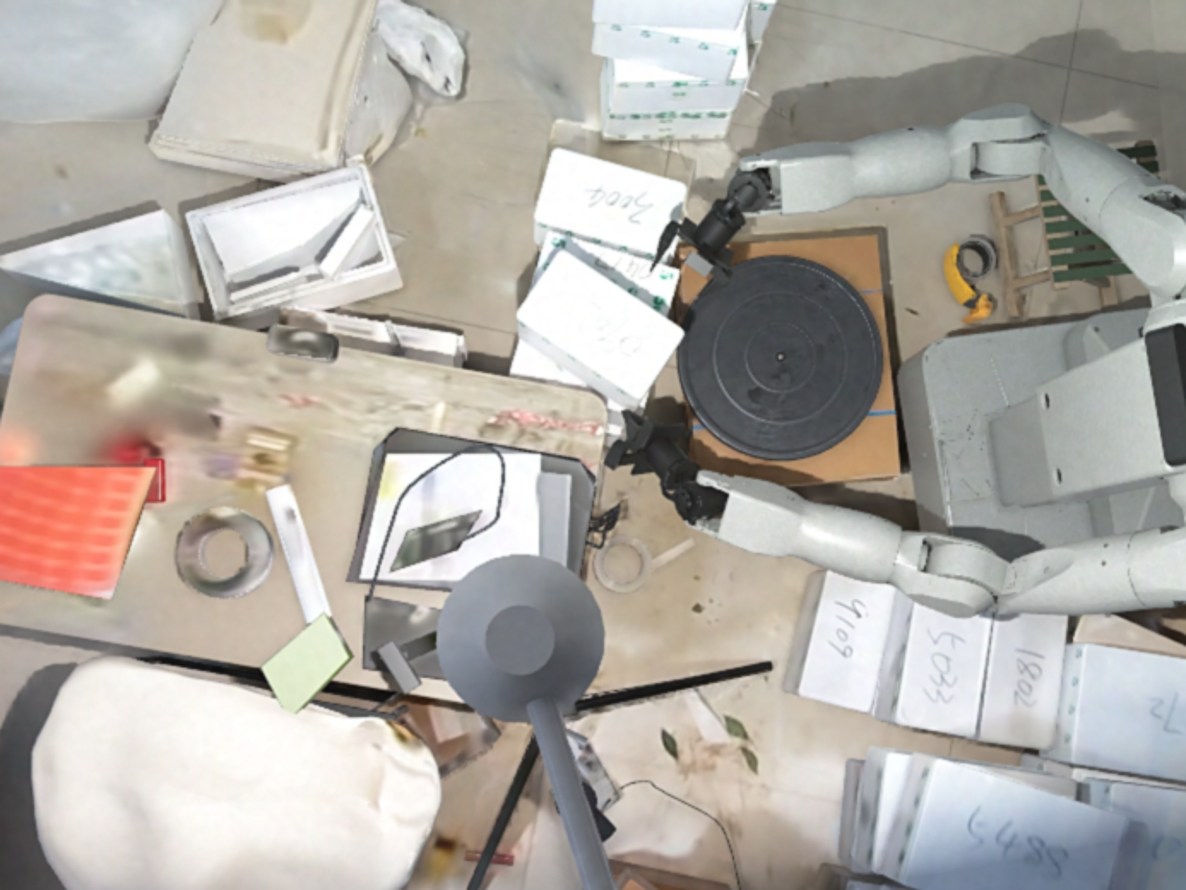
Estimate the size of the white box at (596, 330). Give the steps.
Physical size ≈ 25.8 cm
Opposite edges: (532, 287), (660, 373)
Apparent size = √((660 − 532)² + (373 − 287)²) = 154 px
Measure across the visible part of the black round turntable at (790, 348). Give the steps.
Physical size ≈ 40.0 cm
Opposite edges: (708, 431), (852, 287)
Apparent size = √((852 − 708)² + (431 − 287)²) = 204 px
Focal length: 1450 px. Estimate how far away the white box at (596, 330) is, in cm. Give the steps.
Distance from the camera = focal length × physical size / apparent size = 1450 × 25.8 / 154 = 242.9 cm
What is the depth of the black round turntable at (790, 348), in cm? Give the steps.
Distance from the camera = focal length × physical size / apparent size = 1450 × 40.0 / 204 = 284.3 cm
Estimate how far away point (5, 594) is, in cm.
239.1
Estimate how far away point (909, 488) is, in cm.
297.3
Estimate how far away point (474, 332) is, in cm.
294.5
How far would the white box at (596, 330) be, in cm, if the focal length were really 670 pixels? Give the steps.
Distance from the camera = focal length × physical size / apparent size = 670 × 25.8 / 154 = 112.2 cm
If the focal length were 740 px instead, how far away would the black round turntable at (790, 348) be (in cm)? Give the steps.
Distance from the camera = focal length × physical size / apparent size = 740 × 40.0 / 204 = 145.1 cm
